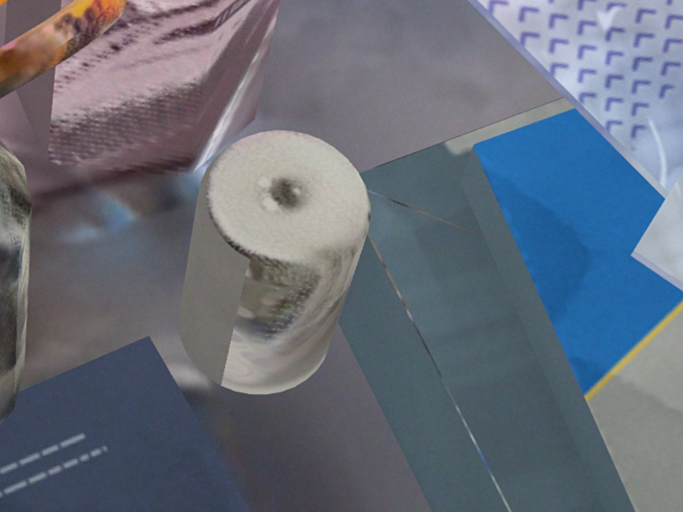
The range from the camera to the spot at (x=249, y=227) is 76.5 cm.
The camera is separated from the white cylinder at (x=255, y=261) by 76.0 cm.
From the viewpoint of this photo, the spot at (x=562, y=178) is 78.6 cm away.
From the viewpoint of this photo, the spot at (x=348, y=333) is 83.9 cm away.
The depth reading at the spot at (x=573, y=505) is 75.8 cm.
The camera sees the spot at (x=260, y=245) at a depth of 76.3 cm.
